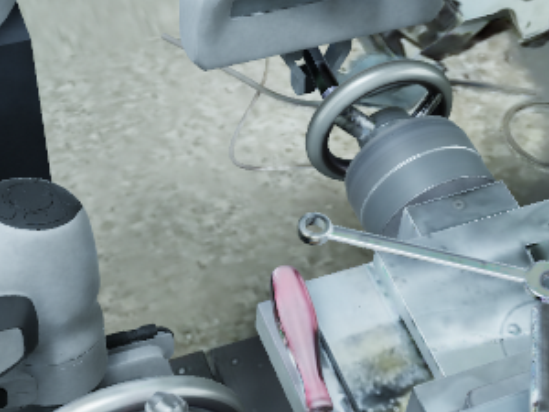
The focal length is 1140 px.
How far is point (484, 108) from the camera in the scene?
2116 millimetres

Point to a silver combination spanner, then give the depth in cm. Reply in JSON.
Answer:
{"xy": [487, 268], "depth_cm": 73.9}

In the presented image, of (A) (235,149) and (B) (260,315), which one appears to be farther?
(A) (235,149)

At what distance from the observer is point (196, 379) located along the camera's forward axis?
847mm

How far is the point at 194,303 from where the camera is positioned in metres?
1.805

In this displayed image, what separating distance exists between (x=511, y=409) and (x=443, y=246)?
10.20 inches

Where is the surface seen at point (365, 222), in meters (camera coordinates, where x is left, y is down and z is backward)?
(-0.065, 0.012, -0.816)

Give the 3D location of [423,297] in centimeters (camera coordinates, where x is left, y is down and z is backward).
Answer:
(-9.6, 5.9, -72.8)

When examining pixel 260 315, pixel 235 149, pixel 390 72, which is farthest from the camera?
pixel 235 149

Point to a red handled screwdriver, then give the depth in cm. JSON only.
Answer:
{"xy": [295, 304], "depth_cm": 71.1}

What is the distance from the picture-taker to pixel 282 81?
2.131 m

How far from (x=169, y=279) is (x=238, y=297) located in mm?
117

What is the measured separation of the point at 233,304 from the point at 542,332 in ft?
4.296

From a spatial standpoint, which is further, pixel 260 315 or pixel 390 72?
pixel 390 72

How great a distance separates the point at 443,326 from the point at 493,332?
0.031 meters

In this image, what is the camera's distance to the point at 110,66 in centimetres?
212.9

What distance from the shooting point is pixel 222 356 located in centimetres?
170.5

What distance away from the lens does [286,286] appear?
721 mm

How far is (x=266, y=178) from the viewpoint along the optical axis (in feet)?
6.492
